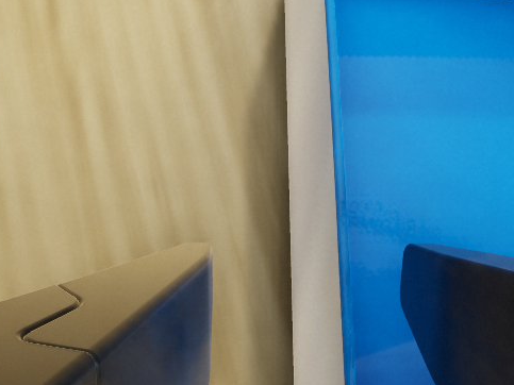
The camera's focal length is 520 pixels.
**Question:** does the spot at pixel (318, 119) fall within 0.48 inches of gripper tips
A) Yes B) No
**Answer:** B

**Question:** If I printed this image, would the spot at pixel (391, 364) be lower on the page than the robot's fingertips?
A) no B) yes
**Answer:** B

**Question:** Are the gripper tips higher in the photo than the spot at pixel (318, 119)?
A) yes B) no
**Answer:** B

